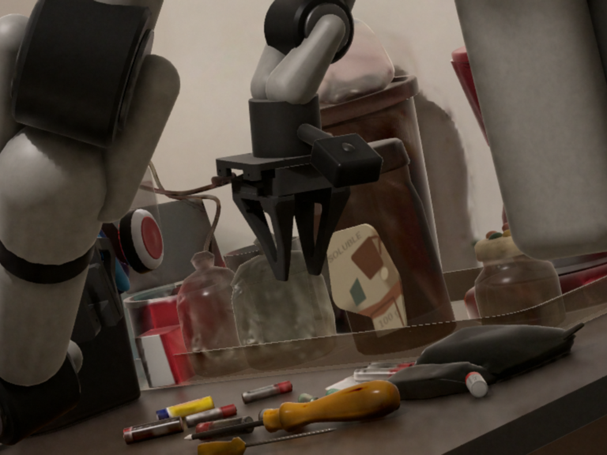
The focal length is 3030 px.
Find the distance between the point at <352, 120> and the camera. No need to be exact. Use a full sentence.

The range from the camera to the point at <352, 120> is 9 feet.

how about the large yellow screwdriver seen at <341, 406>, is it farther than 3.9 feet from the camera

yep

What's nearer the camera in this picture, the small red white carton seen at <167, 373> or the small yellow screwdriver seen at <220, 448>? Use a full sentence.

In this photo, of the small red white carton seen at <167, 373> and the small yellow screwdriver seen at <220, 448>, the one closer to the camera is the small yellow screwdriver.

